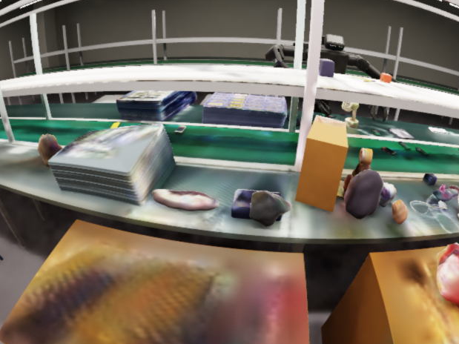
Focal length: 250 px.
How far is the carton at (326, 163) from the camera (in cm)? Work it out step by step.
True size ≈ 14.5 cm
Endpoints: (302, 159), (343, 167)
Size in pixels = √((343 − 302)² + (167 − 159)²) = 42 px
Distance from the camera = focal length × true size / size in pixels = 250 × 14.5 / 42 = 86.3 cm
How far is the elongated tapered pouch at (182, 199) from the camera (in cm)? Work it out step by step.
True size ≈ 25.3 cm
Endpoints: (153, 198), (218, 202)
Size in pixels = √((218 − 153)² + (202 − 198)²) = 65 px
Distance from the camera = focal length × true size / size in pixels = 250 × 25.3 / 65 = 97.3 cm
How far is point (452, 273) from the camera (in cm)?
52.8
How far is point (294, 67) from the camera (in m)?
1.363
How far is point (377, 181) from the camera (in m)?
0.826
